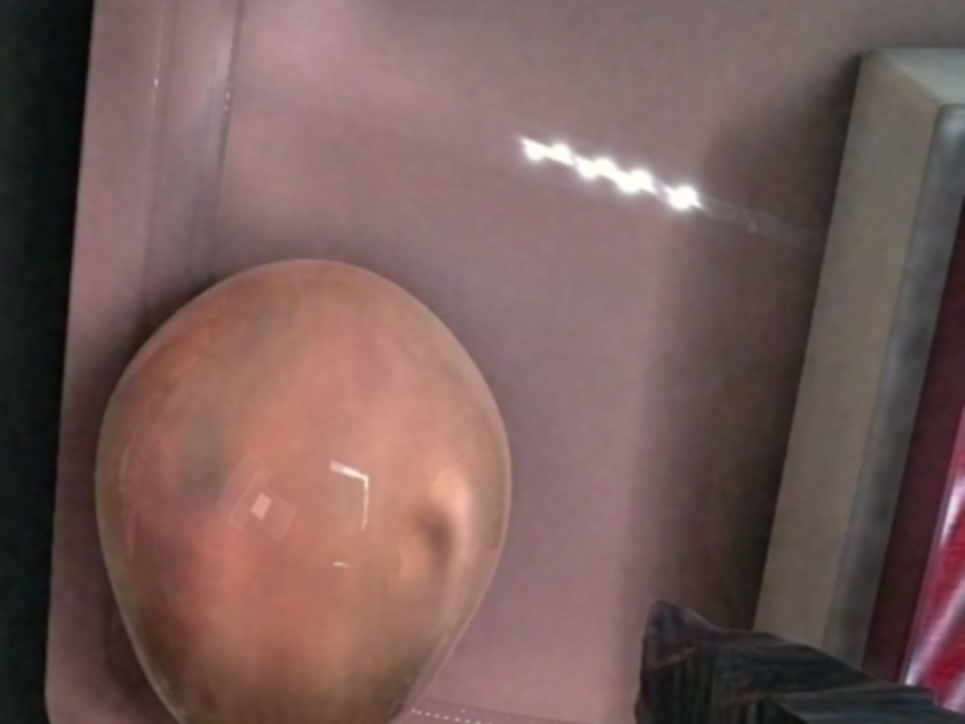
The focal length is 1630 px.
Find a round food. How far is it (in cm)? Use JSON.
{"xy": [260, 428], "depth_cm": 13.9}
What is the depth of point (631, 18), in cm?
16.0
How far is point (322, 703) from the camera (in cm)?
15.2
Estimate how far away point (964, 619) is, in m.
0.161
